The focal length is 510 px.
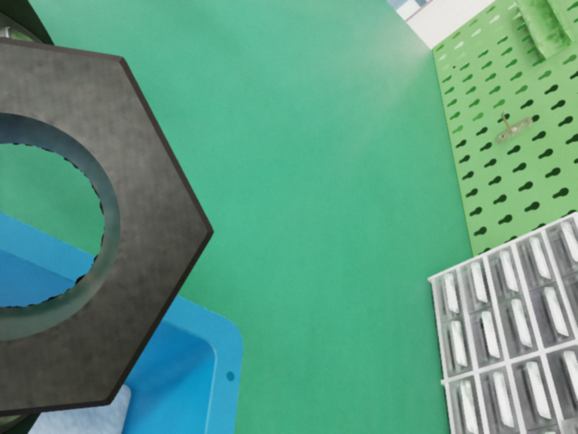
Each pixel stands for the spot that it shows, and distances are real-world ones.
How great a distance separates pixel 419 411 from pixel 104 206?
54.1 cm

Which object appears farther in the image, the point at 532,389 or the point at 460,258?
the point at 460,258

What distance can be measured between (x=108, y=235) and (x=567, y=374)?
0.558m

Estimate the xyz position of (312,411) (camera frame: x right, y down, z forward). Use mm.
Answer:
(22, 183, 481)

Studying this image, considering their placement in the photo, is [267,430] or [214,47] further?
[214,47]

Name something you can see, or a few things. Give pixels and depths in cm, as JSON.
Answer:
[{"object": "black hexagonal nut", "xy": [53, 345], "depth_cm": 11.9}]

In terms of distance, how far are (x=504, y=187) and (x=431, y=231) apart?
20.8 centimetres

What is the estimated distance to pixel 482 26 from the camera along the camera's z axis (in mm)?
1279

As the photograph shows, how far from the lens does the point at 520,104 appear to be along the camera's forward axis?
1039 mm

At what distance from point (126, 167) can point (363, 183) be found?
2.150 ft

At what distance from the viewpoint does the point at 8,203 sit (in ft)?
1.202

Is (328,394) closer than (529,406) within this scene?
Yes

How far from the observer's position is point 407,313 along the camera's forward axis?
68.3 cm

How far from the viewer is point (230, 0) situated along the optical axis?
0.734 metres

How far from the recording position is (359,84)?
3.050 feet

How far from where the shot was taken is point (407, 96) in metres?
1.085

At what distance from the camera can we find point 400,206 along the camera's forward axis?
81.8 cm

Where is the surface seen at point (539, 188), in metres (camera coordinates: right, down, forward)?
(0.438, -0.049, 0.897)
